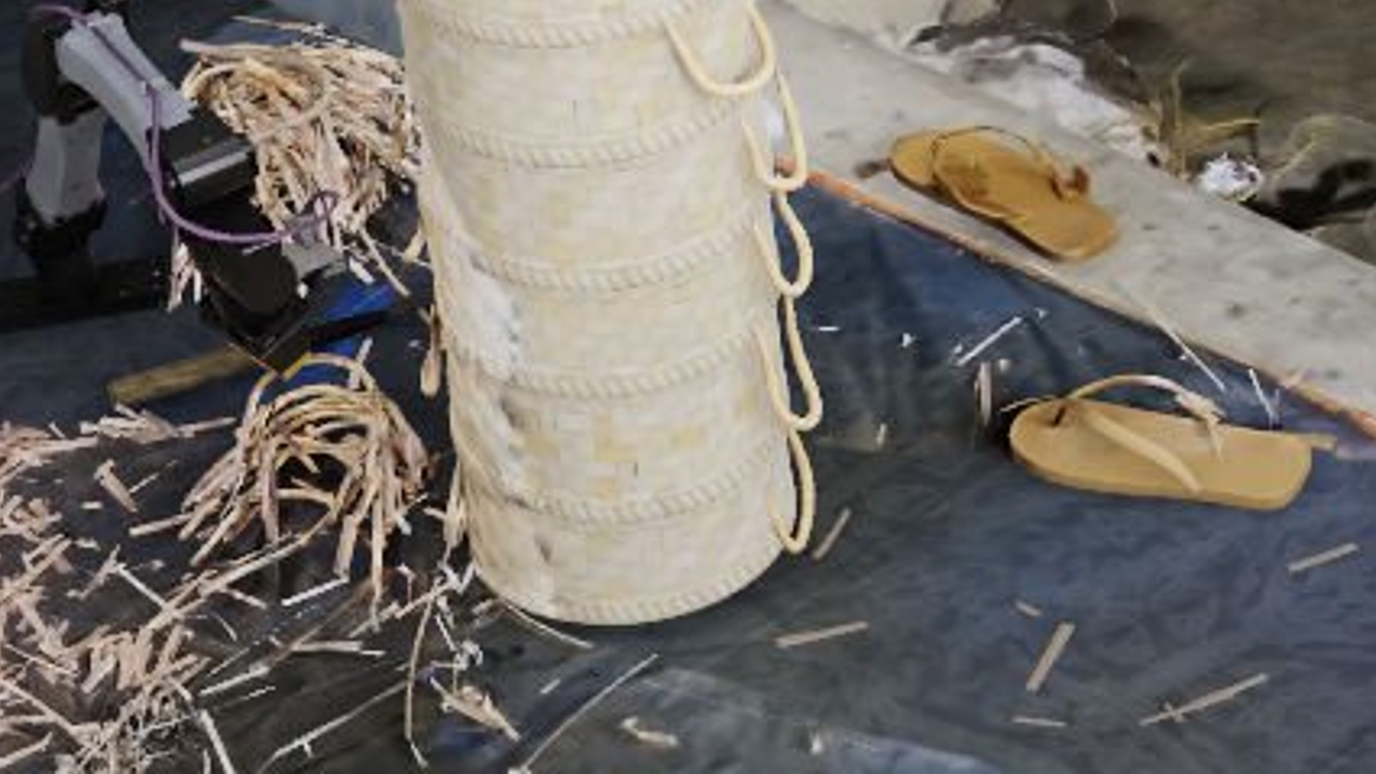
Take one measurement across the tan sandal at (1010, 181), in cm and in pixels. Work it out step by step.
Actual size ≈ 10.1 cm
Edges: (988, 226), (1032, 139)
Apparent size = √((1032 - 988)² + (226 - 139)²) = 97 px
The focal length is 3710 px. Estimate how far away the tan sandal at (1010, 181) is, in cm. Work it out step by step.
Distance from the camera = focal length × actual size / apparent size = 3710 × 10.1 / 97 = 386.3 cm
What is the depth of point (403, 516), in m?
3.389
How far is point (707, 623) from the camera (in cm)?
319.5
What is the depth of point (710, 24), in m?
2.913
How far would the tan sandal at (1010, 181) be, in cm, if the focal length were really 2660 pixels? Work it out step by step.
Distance from the camera = focal length × actual size / apparent size = 2660 × 10.1 / 97 = 277.0 cm
